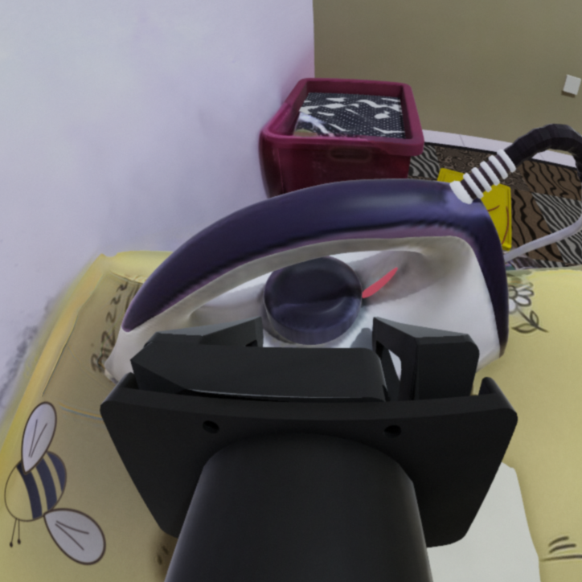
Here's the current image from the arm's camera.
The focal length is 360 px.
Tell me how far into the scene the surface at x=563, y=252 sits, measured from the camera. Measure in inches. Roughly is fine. 36 in
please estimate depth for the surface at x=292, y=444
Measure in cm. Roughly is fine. 7 cm
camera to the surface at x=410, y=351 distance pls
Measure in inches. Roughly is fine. 4 in
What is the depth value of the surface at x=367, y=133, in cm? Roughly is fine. 89 cm
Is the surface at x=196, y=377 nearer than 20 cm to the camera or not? yes
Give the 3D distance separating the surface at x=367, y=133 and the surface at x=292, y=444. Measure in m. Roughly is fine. 0.96 m
